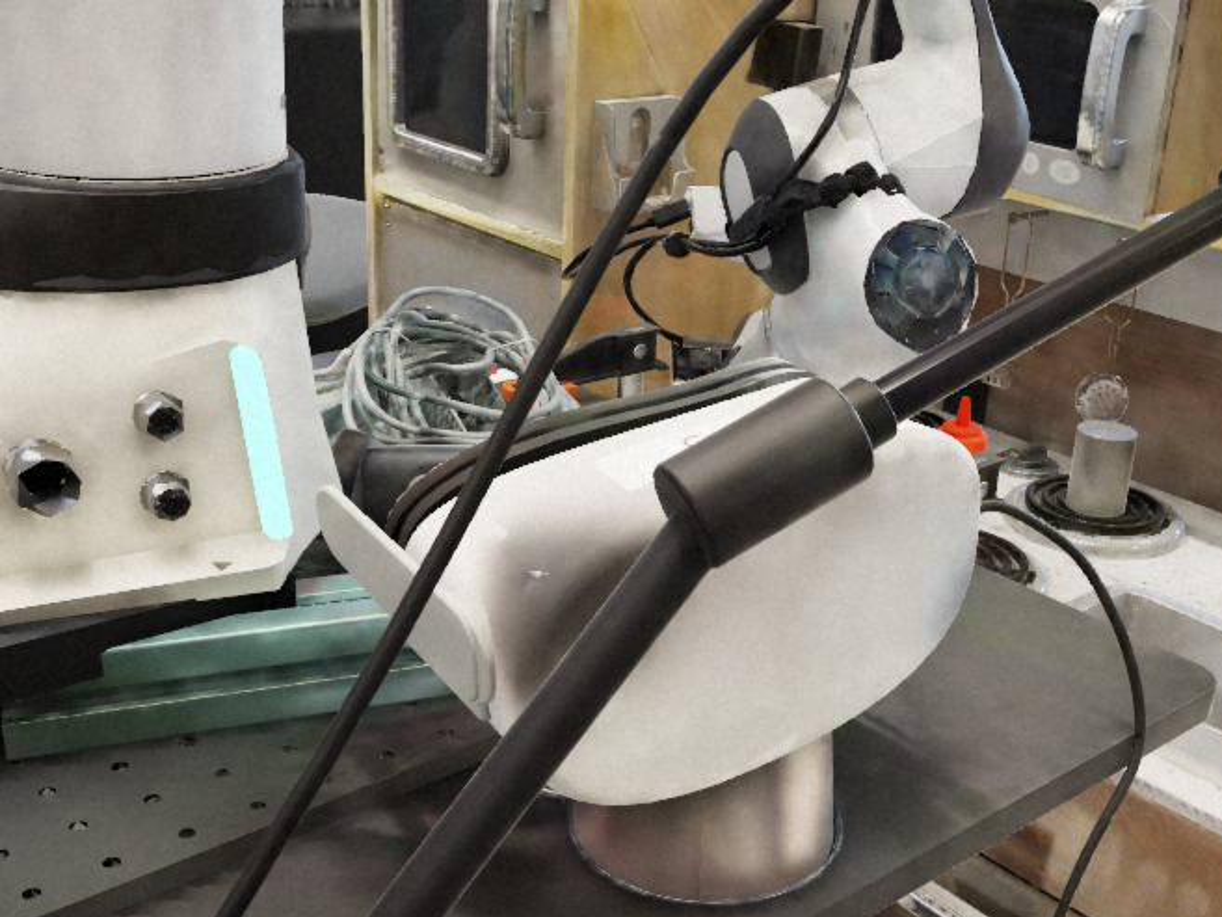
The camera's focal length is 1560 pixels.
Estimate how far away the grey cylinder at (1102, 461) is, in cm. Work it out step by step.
Physical size: about 7.3 cm
Edges: (1093, 516), (1109, 420)
Apparent size = sqrt((1109 - 1093)^2 + (516 - 420)^2) = 97 px
Depth = focal length * physical size / apparent size = 1560 * 7.3 / 97 = 117.4 cm
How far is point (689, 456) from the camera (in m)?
0.331
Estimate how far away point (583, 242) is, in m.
1.117
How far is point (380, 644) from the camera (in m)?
0.345
